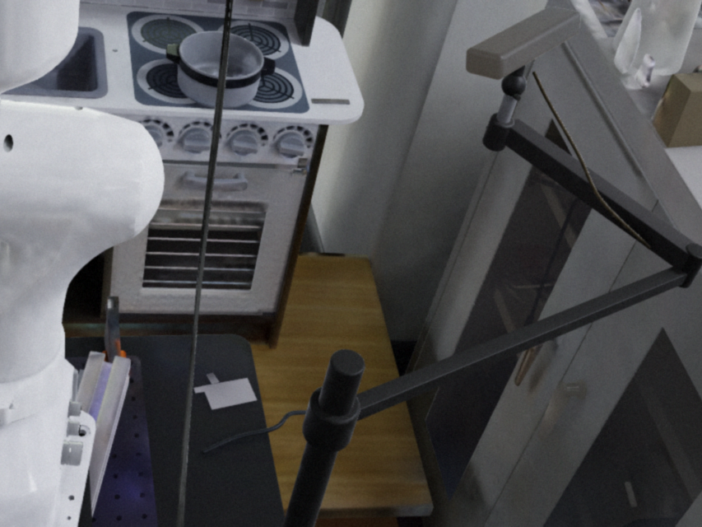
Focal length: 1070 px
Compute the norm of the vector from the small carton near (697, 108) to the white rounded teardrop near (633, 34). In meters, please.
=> 0.16 metres
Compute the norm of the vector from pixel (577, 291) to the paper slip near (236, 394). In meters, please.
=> 0.56 metres
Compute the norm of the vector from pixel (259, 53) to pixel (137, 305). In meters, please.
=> 0.50 metres
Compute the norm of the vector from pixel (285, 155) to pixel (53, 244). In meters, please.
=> 0.83 metres
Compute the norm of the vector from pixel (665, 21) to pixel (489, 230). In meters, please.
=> 0.52 metres
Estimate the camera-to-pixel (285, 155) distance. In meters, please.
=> 1.62 metres
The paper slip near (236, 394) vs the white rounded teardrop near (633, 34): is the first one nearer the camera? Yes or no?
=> Yes
